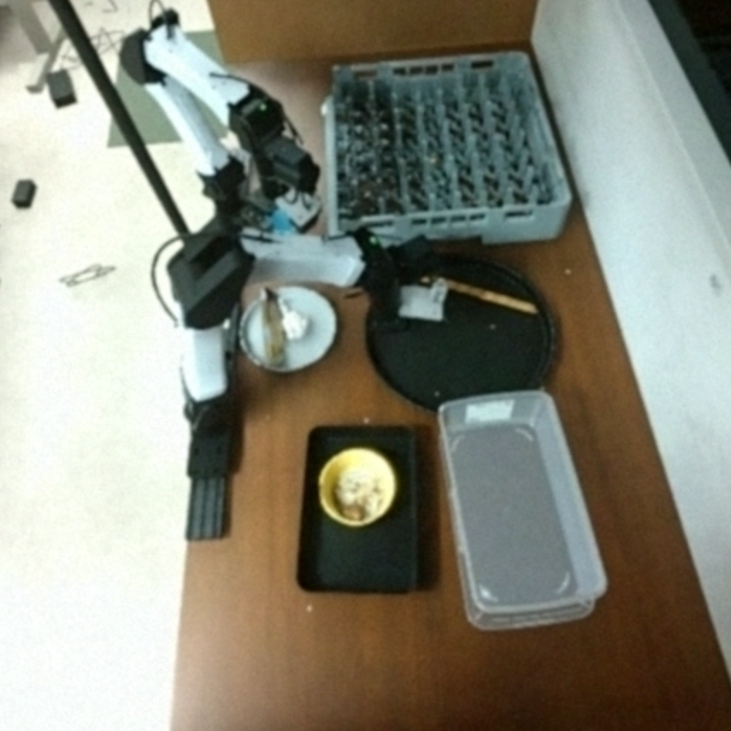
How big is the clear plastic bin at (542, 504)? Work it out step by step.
True size ~ 32.6 cm
Opposite edges: (500, 394), (543, 608)
Size in pixels = sqrt((543 - 500)**2 + (608 - 394)**2) = 218 px
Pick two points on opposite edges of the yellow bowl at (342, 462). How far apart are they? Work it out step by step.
True size ~ 11.9 cm
Opposite edges: (320, 487), (392, 487)
Size in pixels = 392 - 320 = 72 px
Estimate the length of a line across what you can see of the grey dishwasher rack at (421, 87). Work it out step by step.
True size ~ 50.7 cm
Opposite edges: (327, 162), (555, 143)
Size in pixels = sqrt((555 - 327)**2 + (162 - 143)**2) = 229 px
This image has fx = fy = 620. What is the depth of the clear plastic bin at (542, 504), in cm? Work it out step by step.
Depth = focal length * true size / size in pixels = 620 * 32.6 / 218 = 92.7 cm
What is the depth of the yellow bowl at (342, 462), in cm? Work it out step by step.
Depth = focal length * true size / size in pixels = 620 * 11.9 / 72 = 102.5 cm
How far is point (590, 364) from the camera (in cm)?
115.2
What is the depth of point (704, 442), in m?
0.908
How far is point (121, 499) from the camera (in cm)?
181.4
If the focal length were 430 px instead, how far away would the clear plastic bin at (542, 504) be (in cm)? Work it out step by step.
Depth = focal length * true size / size in pixels = 430 * 32.6 / 218 = 64.3 cm
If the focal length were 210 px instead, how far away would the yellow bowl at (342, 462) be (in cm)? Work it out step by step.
Depth = focal length * true size / size in pixels = 210 * 11.9 / 72 = 34.7 cm
